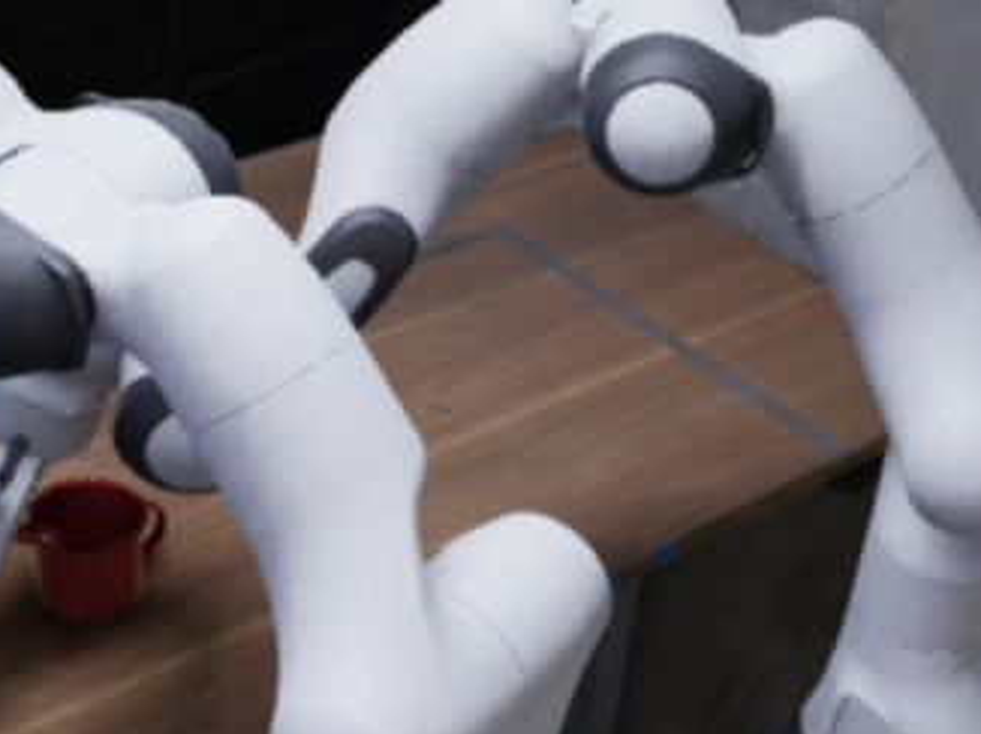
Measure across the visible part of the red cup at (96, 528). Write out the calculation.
Actual span ≈ 11.4 cm
Edges: (96, 479), (96, 618)
Span in pixels = 618 − 479 = 139 px
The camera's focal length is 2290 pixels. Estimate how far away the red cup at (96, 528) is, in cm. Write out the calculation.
Distance from the camera = focal length × actual span ÷ span in pixels = 2290 × 11.4 ÷ 139 = 187.8 cm
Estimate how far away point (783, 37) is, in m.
1.488
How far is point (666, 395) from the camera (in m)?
2.194
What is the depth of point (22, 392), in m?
1.585
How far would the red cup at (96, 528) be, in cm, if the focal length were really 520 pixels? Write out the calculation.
Distance from the camera = focal length × actual span ÷ span in pixels = 520 × 11.4 ÷ 139 = 42.6 cm
